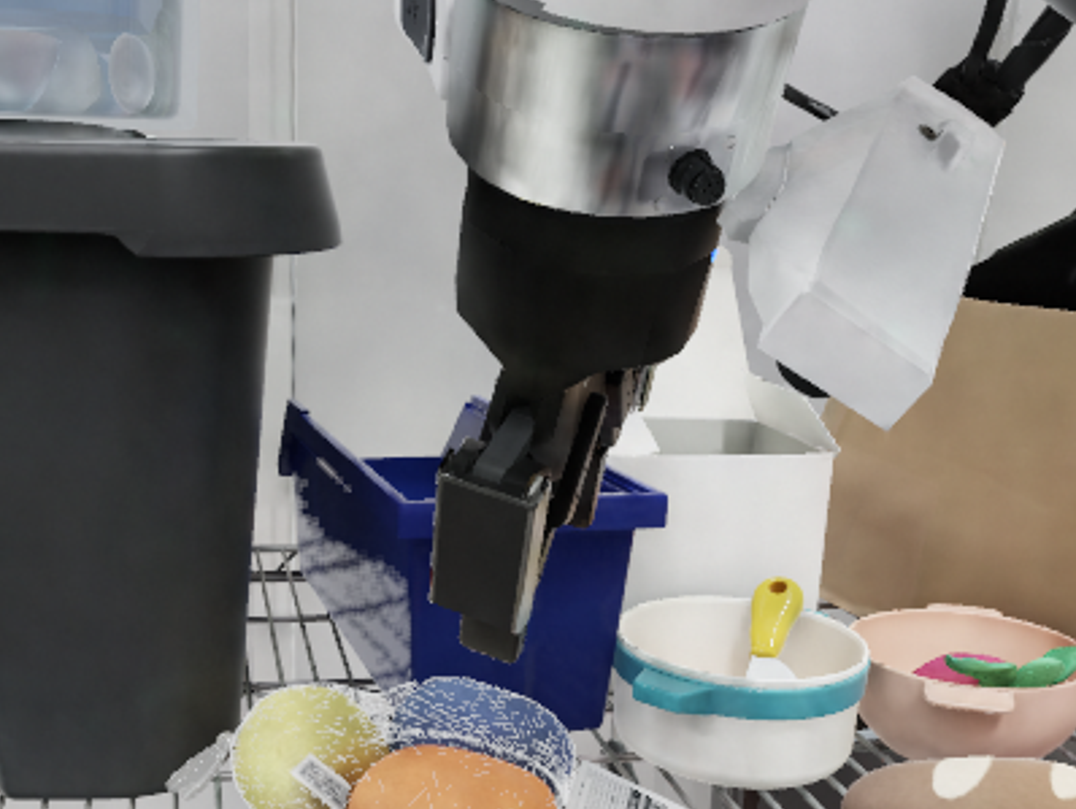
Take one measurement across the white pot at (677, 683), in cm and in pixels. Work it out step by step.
Actual span ~ 11.5 cm
Opposite edges: (616, 672), (856, 712)
Apparent span = sqrt((856 - 616)**2 + (712 - 672)**2) = 243 px
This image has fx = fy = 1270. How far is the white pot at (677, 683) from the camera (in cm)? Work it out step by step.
Distance from the camera = focal length * actual span / apparent span = 1270 * 11.5 / 243 = 60.1 cm
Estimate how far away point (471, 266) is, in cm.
36.8
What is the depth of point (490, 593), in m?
0.385
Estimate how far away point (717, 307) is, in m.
0.865
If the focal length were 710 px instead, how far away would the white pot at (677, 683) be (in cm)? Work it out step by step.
Distance from the camera = focal length * actual span / apparent span = 710 * 11.5 / 243 = 33.6 cm
